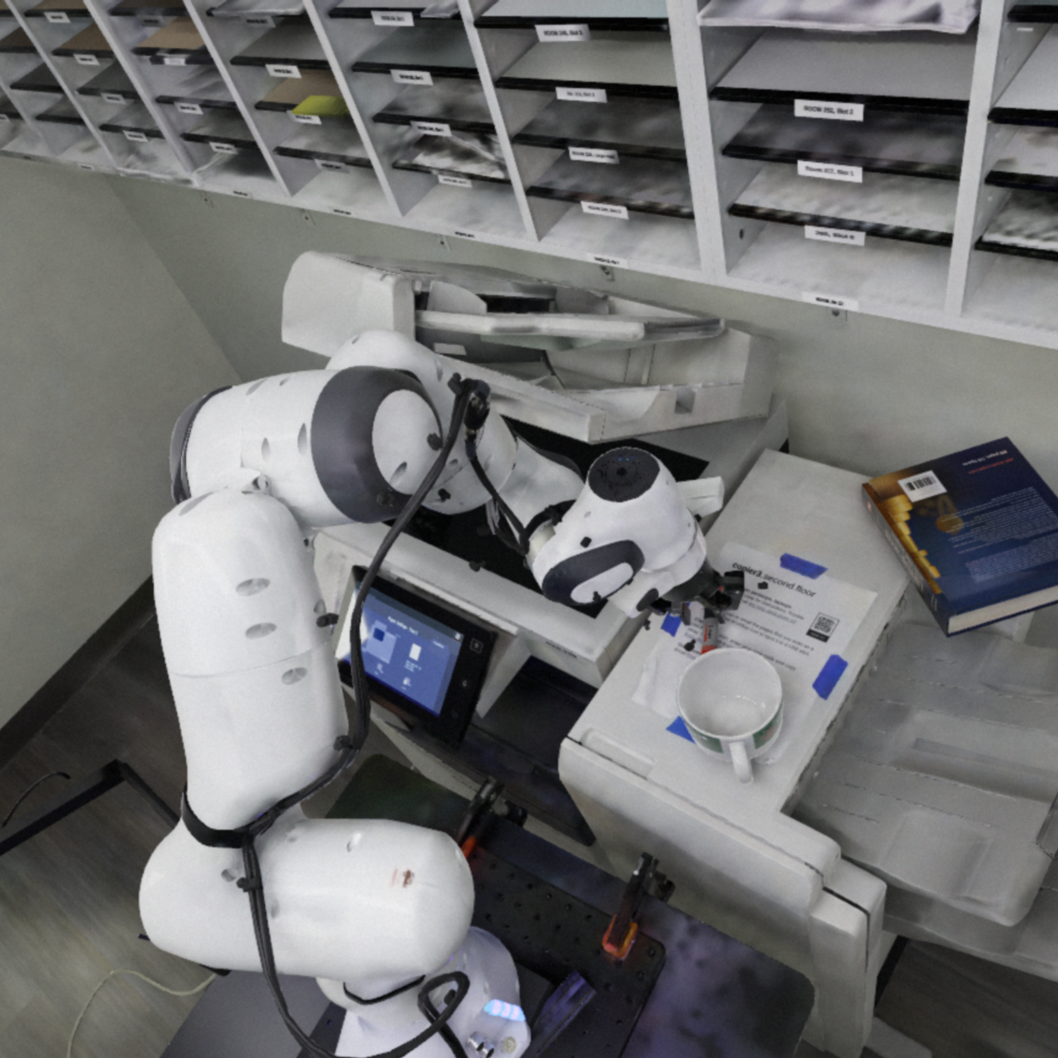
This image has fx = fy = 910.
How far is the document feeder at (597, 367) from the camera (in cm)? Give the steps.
Real size ≈ 70.9 cm
Edge pixels: (282, 296), (768, 406)
Size in the image = sqrt((768 - 282)^2 + (406 - 296)^2) = 498 px
Depth = focal length * real size / size in the image = 910 * 70.9 / 498 = 129.6 cm
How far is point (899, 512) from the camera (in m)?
1.17
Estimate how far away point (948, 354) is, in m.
1.27
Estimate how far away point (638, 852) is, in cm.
128.2
